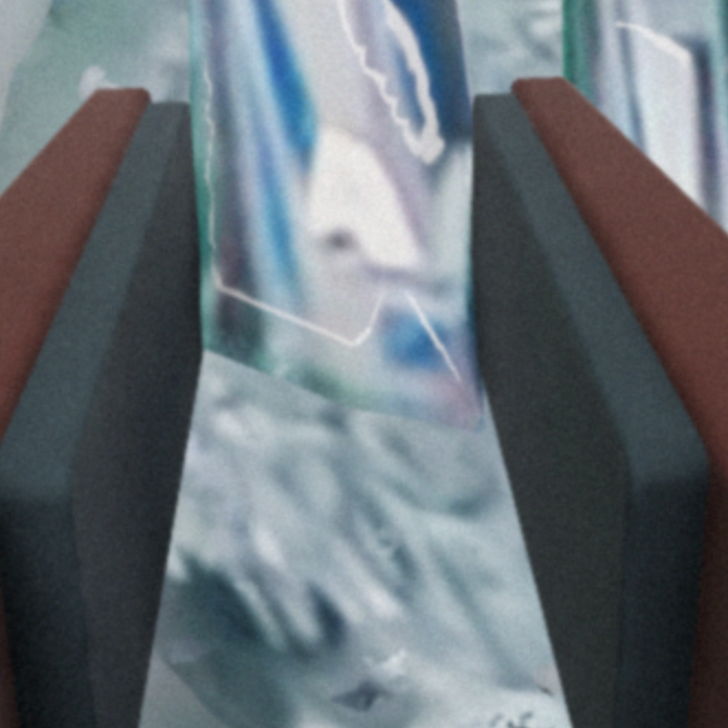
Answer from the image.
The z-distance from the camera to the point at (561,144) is 3.6 inches.
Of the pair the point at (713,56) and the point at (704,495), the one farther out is the point at (713,56).
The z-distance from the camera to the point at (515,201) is 3.4 inches.
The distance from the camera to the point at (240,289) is 4.4 inches.
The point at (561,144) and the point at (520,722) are 3.2 inches apart.
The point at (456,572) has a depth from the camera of 6.1 inches.
